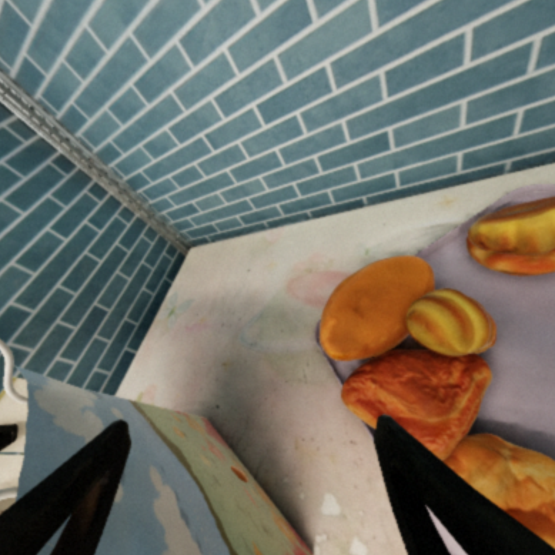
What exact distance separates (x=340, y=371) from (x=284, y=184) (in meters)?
0.373

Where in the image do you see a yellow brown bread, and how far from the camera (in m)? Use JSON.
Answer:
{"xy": [512, 223], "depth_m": 0.267}

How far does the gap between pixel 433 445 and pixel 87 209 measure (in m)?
0.737

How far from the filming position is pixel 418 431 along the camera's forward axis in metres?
0.231

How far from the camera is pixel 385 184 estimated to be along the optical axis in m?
0.451

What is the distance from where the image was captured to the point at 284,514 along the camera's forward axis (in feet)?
0.918

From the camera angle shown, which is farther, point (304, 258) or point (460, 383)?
point (304, 258)

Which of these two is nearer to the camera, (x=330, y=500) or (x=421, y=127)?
(x=330, y=500)

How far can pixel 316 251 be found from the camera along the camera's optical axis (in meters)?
0.469

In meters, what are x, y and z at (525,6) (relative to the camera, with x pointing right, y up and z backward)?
(0.261, 0.290, -0.243)

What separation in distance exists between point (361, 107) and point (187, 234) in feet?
1.880

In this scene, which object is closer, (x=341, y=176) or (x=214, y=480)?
(x=214, y=480)

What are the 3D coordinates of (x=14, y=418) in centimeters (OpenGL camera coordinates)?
(-22.7, -11.9, -19.7)

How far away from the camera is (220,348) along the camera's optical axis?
447mm

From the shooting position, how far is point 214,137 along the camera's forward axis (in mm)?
428

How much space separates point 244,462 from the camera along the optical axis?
32.5 cm

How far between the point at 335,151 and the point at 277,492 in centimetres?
50.4

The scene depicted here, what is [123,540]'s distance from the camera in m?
0.137
